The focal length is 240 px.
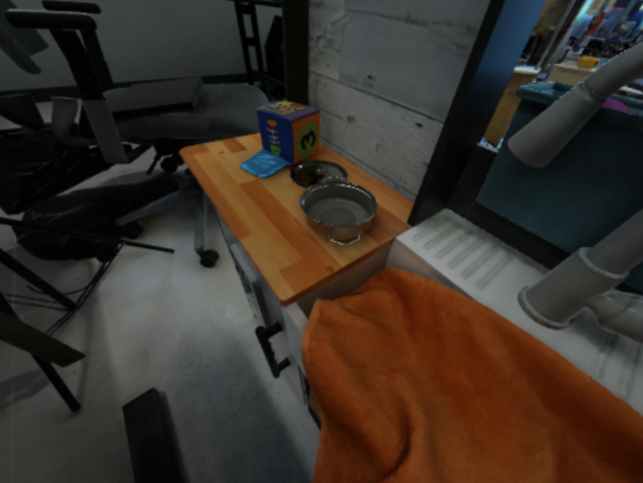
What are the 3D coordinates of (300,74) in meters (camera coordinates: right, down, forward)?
(-0.032, -0.312, 0.447)

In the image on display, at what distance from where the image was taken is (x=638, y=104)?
7.47 inches

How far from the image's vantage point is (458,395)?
0.641 ft

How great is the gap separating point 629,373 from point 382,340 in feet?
0.707

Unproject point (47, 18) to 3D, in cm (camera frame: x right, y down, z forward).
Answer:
(-51.7, -43.0, 51.3)

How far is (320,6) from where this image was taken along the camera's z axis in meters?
0.370

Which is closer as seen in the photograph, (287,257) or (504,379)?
(504,379)

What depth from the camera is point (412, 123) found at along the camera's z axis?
308 mm

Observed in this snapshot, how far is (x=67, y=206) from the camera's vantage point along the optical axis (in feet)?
3.828

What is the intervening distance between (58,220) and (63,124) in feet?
1.850

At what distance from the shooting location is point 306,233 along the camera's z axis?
30.5 centimetres

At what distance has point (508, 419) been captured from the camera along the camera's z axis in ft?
0.552

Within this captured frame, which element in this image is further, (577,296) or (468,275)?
(468,275)

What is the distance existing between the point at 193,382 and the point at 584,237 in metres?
0.886

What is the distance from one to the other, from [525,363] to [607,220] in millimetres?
143

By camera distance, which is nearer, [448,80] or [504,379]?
[504,379]

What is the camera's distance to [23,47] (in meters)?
0.785
